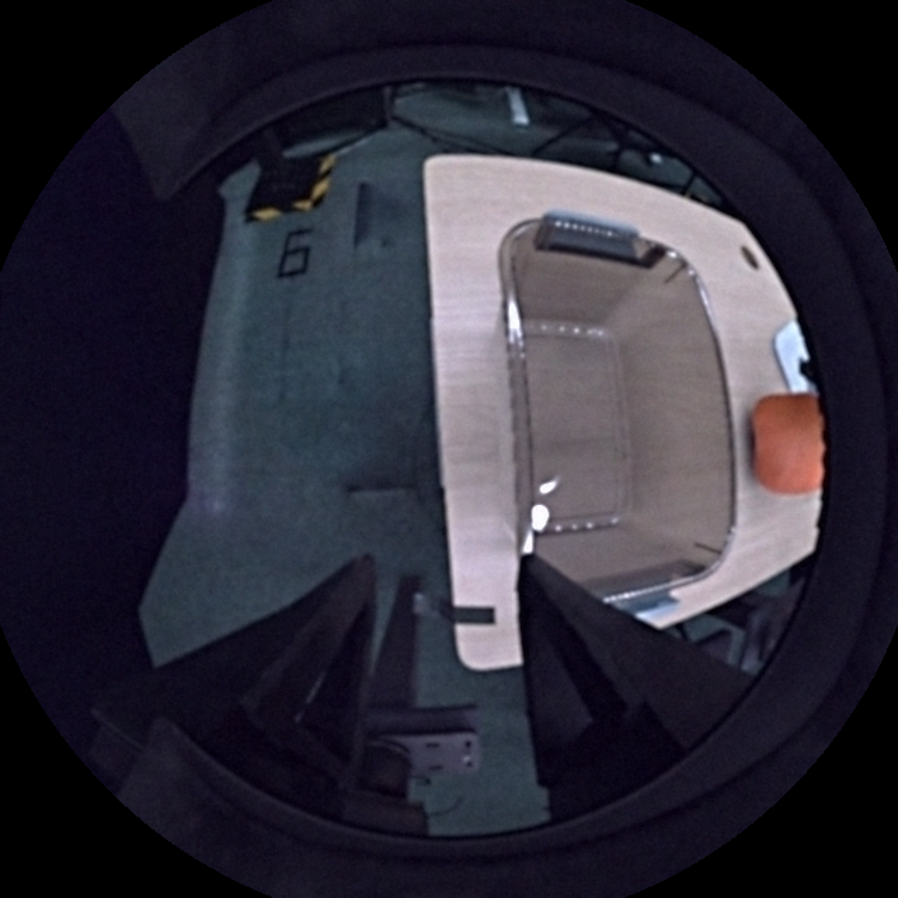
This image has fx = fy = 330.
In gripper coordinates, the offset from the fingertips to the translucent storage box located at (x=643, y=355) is 17.7 cm right, 4.7 cm up and 19.5 cm forward.
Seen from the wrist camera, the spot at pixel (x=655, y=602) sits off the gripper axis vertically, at 9.6 cm down.
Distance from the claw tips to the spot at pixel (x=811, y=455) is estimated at 39.6 cm.
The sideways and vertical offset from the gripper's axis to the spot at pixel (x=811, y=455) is 38.2 cm right and 1.3 cm down.
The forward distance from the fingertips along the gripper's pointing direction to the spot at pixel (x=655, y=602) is 5.0 cm.
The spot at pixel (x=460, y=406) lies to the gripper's right.
